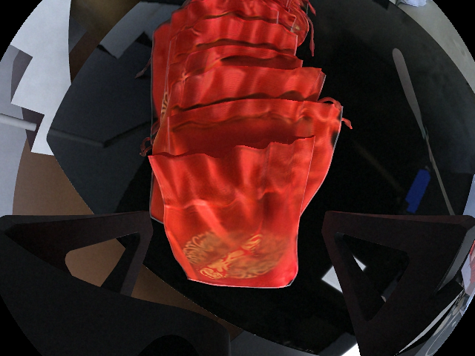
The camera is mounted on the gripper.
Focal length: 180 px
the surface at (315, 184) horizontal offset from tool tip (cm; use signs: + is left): -6
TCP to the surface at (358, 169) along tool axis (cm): 6
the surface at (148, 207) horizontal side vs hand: left
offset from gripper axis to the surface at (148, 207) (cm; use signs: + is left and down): 9, 2
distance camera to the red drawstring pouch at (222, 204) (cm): 10
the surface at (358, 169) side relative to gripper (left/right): right
